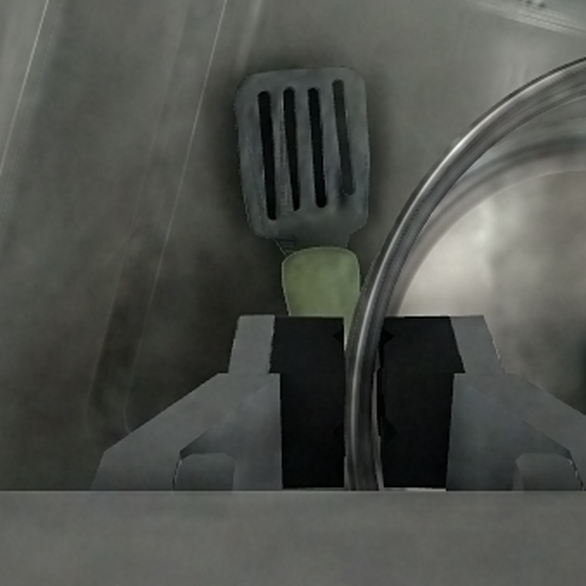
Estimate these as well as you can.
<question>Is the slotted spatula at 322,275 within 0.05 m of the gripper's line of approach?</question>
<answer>Yes</answer>
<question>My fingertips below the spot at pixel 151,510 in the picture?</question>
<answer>No</answer>
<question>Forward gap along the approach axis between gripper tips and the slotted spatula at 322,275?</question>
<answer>Approximately 0.070 m</answer>
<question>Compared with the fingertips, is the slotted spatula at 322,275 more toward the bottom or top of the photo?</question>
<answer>Top</answer>
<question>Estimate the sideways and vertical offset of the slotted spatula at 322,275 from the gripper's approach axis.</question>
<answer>Left: 0.006 m, then down: 0.022 m</answer>
